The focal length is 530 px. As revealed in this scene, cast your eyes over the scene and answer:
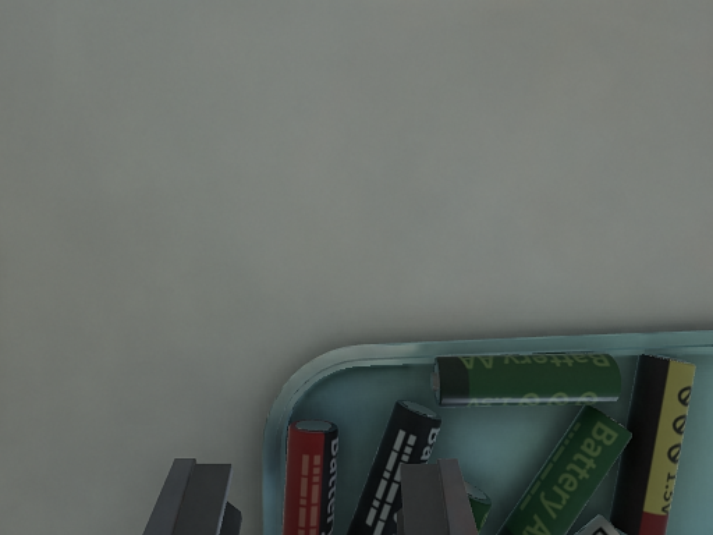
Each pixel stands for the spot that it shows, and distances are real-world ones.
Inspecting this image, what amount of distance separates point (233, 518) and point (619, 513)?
0.344 ft

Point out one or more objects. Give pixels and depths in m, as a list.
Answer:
- green battery (552, 488): 0.144 m

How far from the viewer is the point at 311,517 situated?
142mm

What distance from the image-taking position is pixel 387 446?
0.14 m

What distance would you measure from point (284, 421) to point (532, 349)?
0.07 m

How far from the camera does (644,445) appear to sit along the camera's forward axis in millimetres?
145

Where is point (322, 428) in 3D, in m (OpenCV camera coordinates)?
(-0.009, 0.044, 0.146)

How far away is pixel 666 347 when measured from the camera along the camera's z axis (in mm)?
151

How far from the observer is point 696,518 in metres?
0.16

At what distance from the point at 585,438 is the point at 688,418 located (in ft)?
0.12

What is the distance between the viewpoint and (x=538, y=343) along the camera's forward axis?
0.15 meters

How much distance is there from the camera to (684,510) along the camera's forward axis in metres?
0.16

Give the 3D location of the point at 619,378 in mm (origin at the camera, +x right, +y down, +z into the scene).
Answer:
(70, 30, 143)

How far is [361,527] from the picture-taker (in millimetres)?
144
